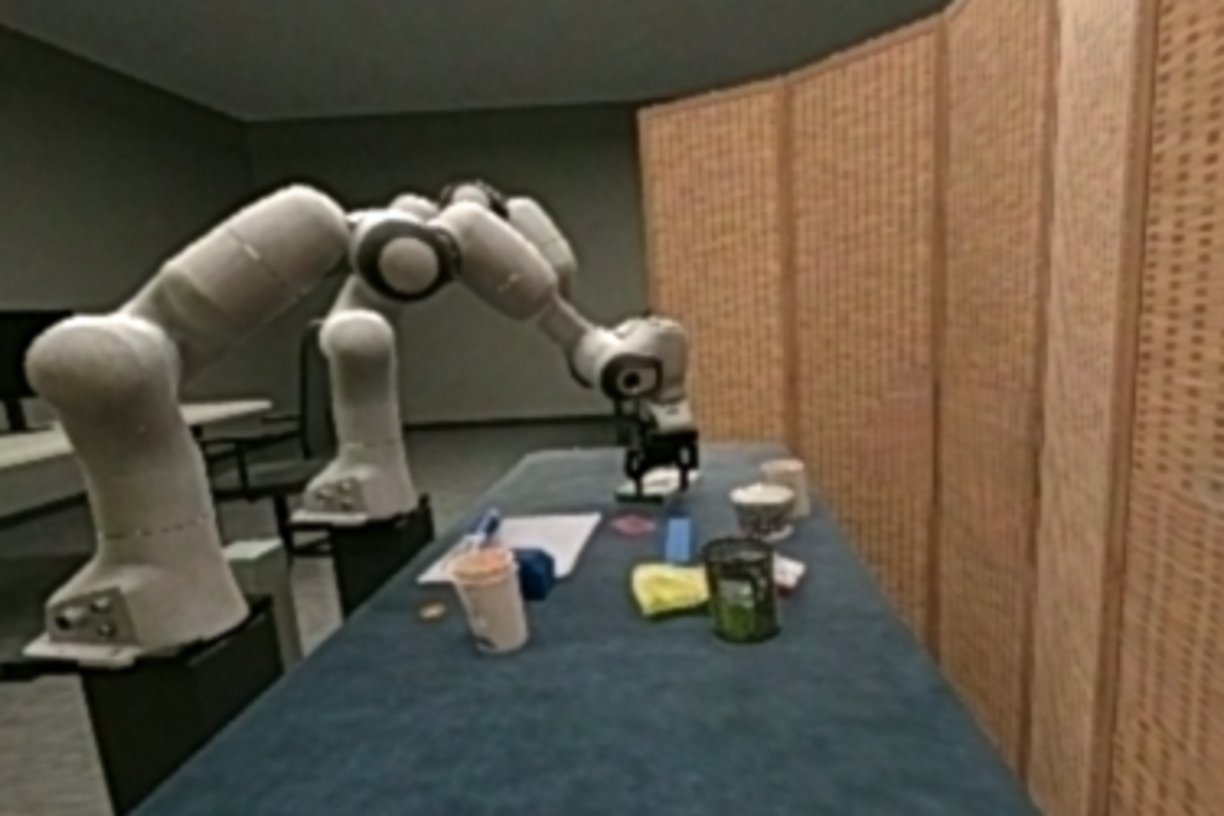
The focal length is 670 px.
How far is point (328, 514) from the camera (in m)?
1.28
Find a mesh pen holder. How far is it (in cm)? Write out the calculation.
Location: (749, 585)
Endpoints: (736, 535), (742, 642)
Span in pixels = sqrt((742 - 736)**2 + (642 - 535)**2) = 107 px
True span ~ 13.0 cm
Depth = focal length * true span / span in pixels = 670 * 13.0 / 107 = 81.4 cm
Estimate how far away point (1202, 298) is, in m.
0.57
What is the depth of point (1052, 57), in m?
1.08
